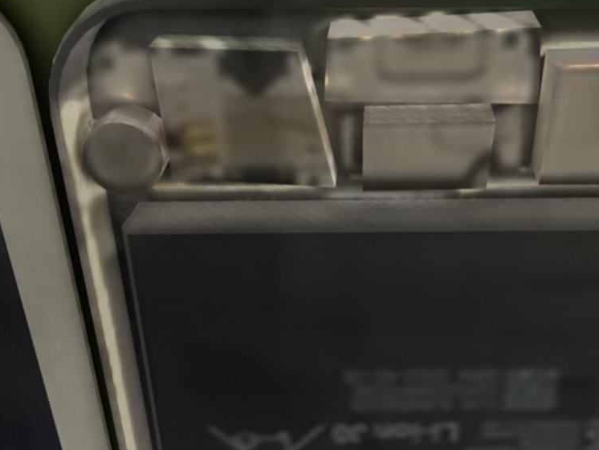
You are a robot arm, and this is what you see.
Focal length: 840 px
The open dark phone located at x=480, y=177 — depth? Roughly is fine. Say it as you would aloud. eight centimetres
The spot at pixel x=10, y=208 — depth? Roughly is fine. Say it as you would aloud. nine centimetres
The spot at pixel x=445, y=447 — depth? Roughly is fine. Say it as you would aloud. ten centimetres
